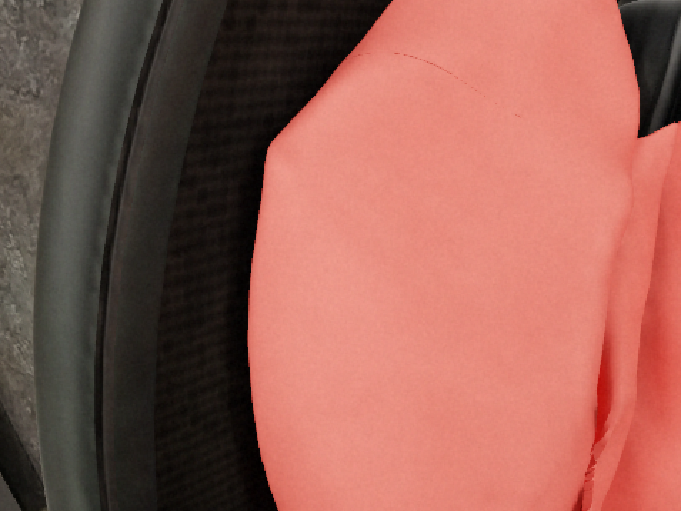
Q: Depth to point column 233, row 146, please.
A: Roughly 12.6 centimetres
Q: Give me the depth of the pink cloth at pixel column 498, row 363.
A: Roughly 11.8 centimetres
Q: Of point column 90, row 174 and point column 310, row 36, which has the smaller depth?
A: Point column 90, row 174
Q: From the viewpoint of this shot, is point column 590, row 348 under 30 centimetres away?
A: Yes
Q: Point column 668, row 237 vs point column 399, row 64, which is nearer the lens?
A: Point column 399, row 64
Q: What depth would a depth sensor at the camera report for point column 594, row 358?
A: Roughly 12.2 centimetres
